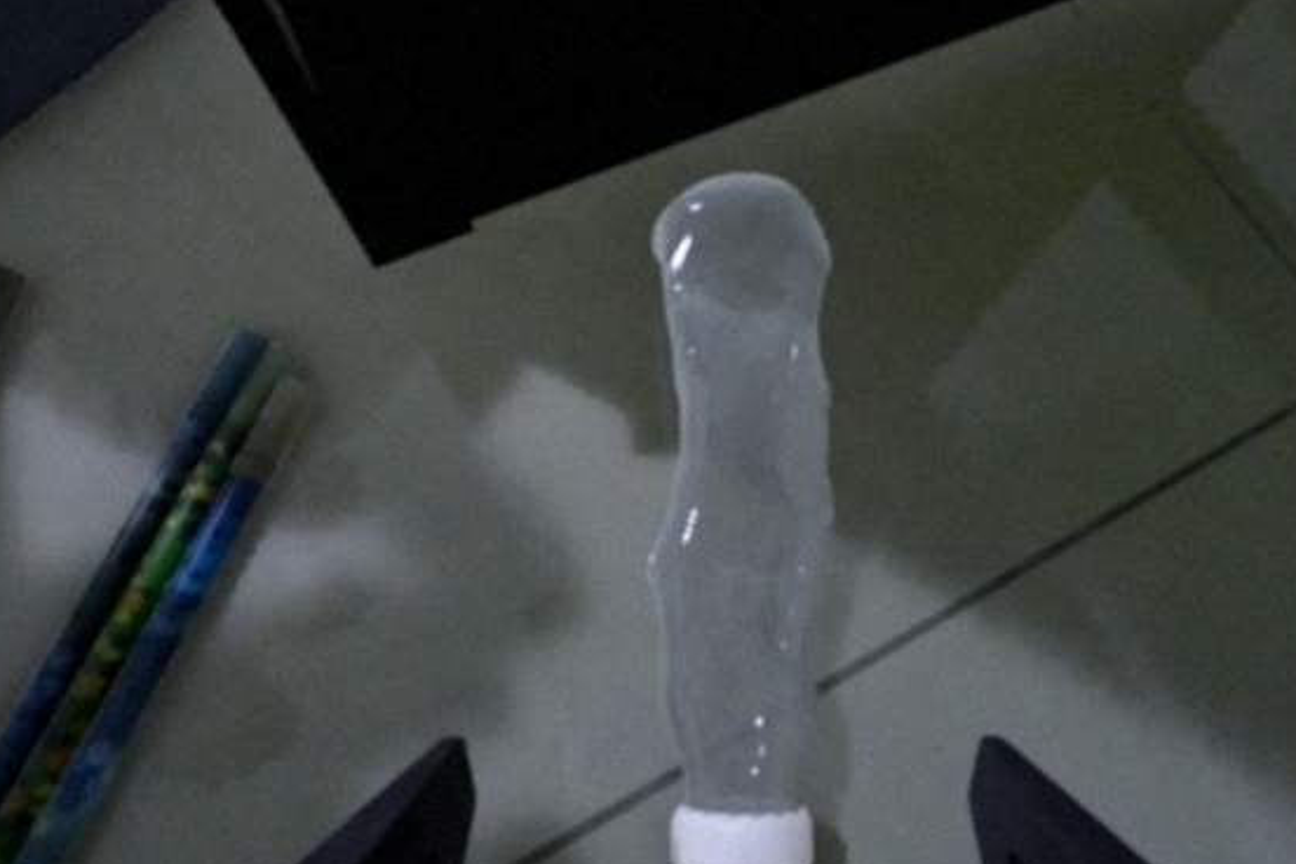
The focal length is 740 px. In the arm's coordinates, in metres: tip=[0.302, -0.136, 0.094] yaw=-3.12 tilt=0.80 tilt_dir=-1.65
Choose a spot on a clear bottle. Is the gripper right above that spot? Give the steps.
Clear bottle: pixel (743, 407)
Spot straight below the gripper: (701, 749)
Error right in the picture ≈ 0.008 m
Error up in the picture ≈ 0.072 m
Picture right, in the arm's axes = (cos(yaw), sin(yaw)) = (cos(-3.12), sin(-3.12)) = (-1.000, -0.022)
Picture up, in the arm's axes = (-sin(yaw), cos(yaw)) = (0.022, -1.000)
Move = error right × picture right + error up × picture up = 0.008 × (-1.000, -0.022) + 0.072 × (0.022, -1.000) = (-0.006, -0.072) m
Target = tip + move = (0.302, -0.136) + (-0.006, -0.072) = (0.296, -0.208) m
Length of the move = √((-0.006)² + (-0.072)²) = 0.072 m
Lined up (within 0.02 m)? 0.072 ≥ 0.02, so no
